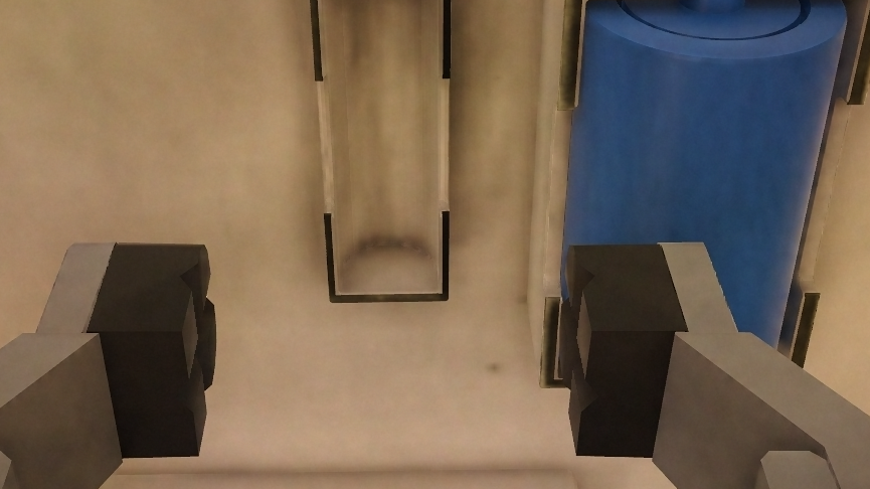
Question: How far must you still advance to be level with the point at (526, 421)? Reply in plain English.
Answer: Depth-wise, along the approach, the point at (526, 421) lies in front of the fingers by 4.4 centimetres.

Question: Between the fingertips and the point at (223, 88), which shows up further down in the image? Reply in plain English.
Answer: The fingertips are further down in the image.

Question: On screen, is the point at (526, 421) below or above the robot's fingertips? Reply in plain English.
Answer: In the 2D image, the point at (526, 421) is below the robot's fingertips.

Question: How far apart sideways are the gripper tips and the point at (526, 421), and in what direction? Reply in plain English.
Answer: Seen from the wrist camera, the point at (526, 421) is offset from the fingertips by 2.4 centimetres to the right.

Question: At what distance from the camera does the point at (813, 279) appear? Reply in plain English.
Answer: The depth at the point at (813, 279) is 17.1 centimetres.

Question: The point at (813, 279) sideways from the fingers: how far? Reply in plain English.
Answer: The left/right gap between the gripper fingers and the point at (813, 279) measures 6.1 centimetres to the right.

